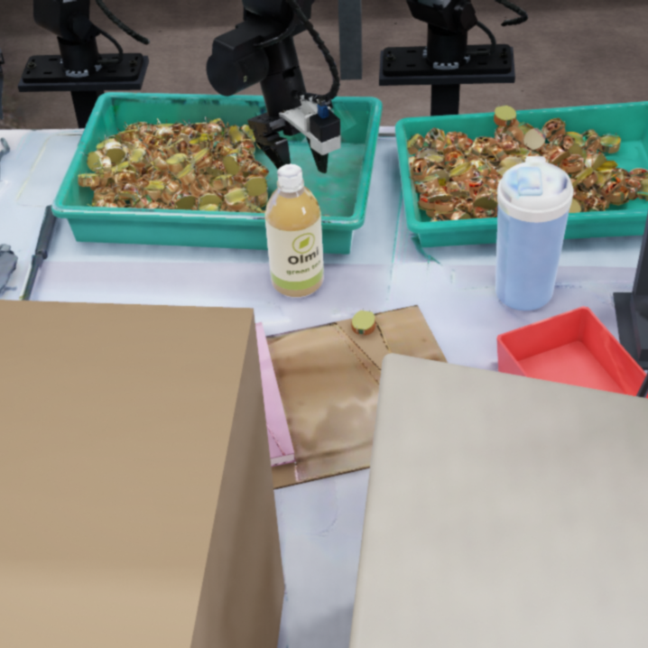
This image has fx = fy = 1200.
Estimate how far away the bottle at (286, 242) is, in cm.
152.7
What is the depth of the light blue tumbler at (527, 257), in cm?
142.9
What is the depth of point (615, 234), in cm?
159.1
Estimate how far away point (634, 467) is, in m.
0.898
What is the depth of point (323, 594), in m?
1.267
